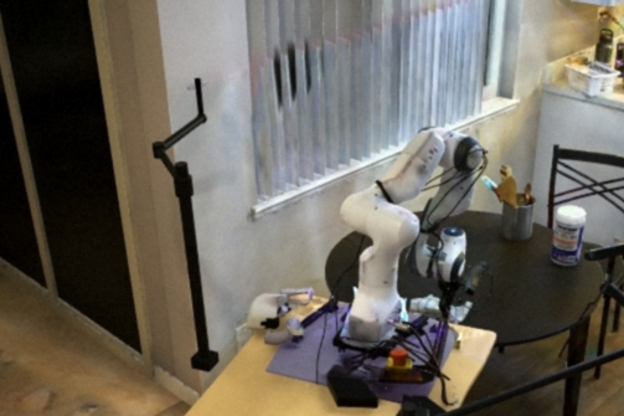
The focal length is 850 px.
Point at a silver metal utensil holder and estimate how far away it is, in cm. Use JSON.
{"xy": [514, 226], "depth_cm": 346.5}
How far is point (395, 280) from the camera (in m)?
2.48
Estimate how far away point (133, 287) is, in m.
3.75
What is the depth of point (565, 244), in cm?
325.8
